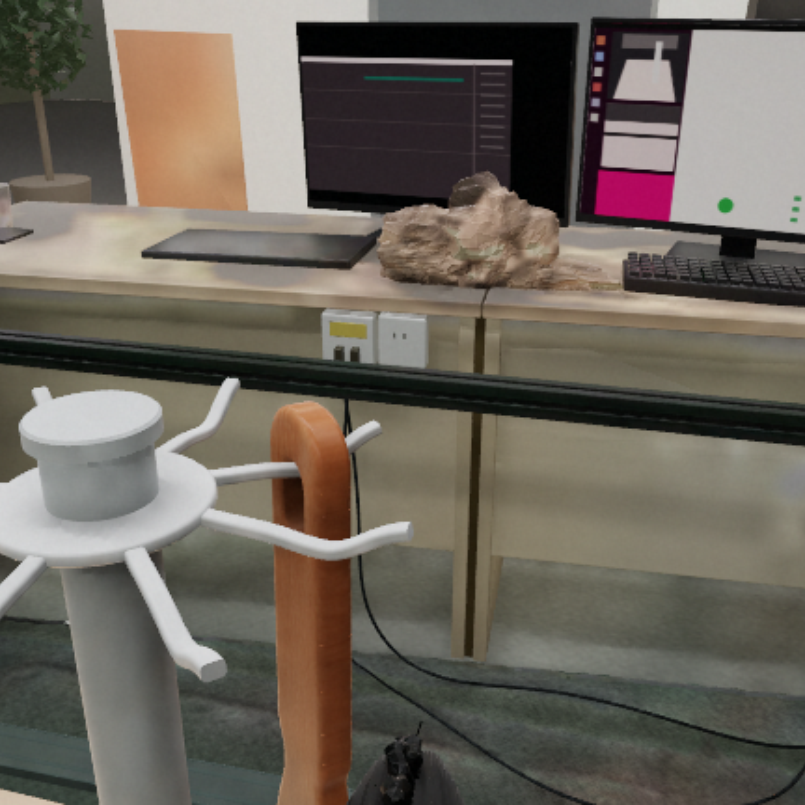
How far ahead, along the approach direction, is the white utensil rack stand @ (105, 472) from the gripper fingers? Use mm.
Still 65 millimeters.
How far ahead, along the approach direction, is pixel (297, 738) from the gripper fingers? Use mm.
Still 100 millimeters.
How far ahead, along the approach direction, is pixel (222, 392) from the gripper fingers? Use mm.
Still 127 millimeters.
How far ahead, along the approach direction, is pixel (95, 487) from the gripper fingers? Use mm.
Still 65 millimeters.
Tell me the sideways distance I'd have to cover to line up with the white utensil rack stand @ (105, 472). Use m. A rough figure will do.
Just about 0.05 meters left.
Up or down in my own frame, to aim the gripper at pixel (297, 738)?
You'd move down.
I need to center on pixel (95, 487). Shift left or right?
From what I can see, left.
